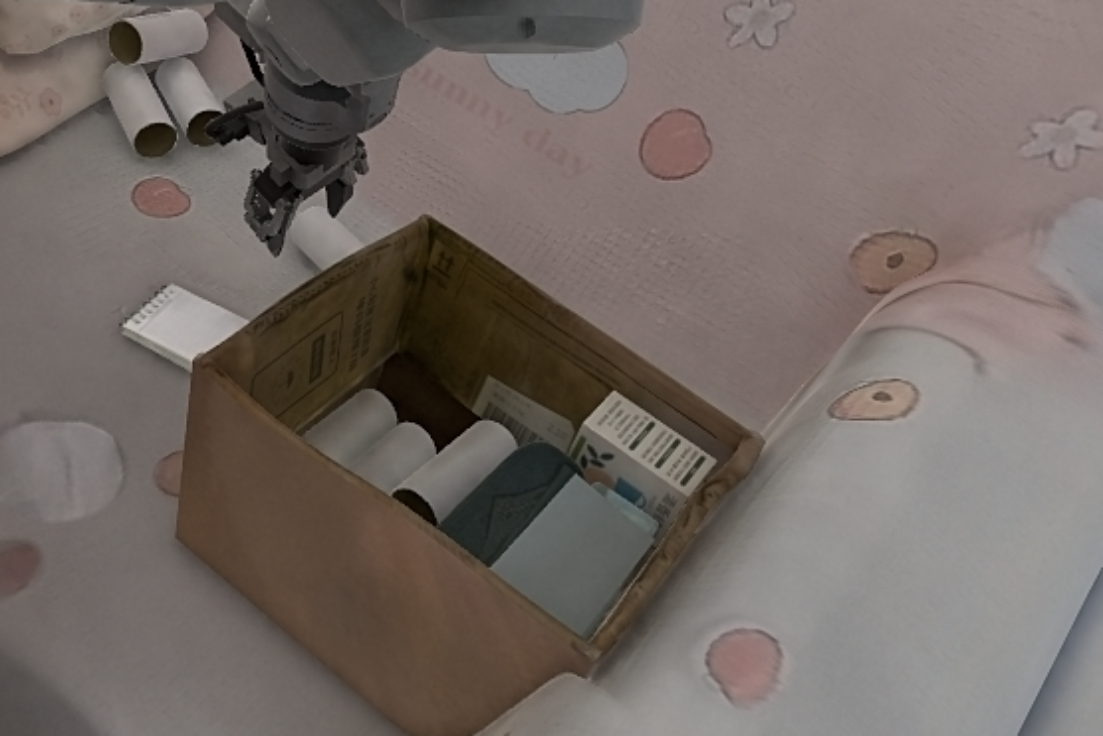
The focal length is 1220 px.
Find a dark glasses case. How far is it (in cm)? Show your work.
Pixel: (487, 522)
Opposite edges: (488, 475), (531, 522)
Apparent size = √((531 - 488)² + (522 - 475)²) = 64 px
True size ≈ 4.4 cm
Depth = focal length × true size / apparent size = 1220 × 4.4 / 64 = 83.9 cm
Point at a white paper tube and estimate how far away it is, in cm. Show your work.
Pixel: (137, 114)
Opposite edges: (116, 61), (162, 154)
Apparent size = √((162 - 116)² + (154 - 61)²) = 104 px
True size ≈ 10.6 cm
Depth = focal length × true size / apparent size = 1220 × 10.6 / 104 = 124.3 cm
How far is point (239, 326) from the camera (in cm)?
103.8
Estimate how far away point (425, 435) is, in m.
0.956
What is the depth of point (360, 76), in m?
0.616
